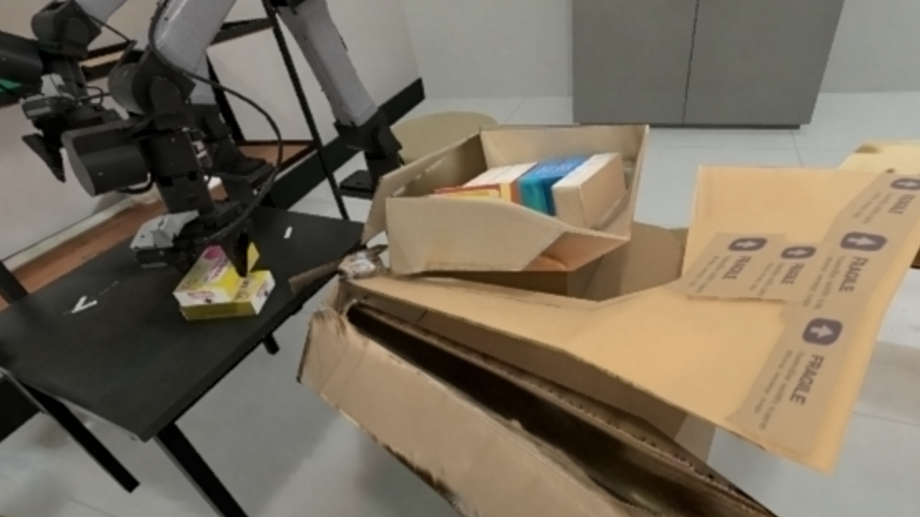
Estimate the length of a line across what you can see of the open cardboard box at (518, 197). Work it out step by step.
Physical size ≈ 33.7 cm
Edge pixels: (372, 202), (637, 194)
Apparent size = √((637 - 372)² + (202 - 194)²) = 265 px
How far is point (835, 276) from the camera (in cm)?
39.5
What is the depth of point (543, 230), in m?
0.491
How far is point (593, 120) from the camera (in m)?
2.139
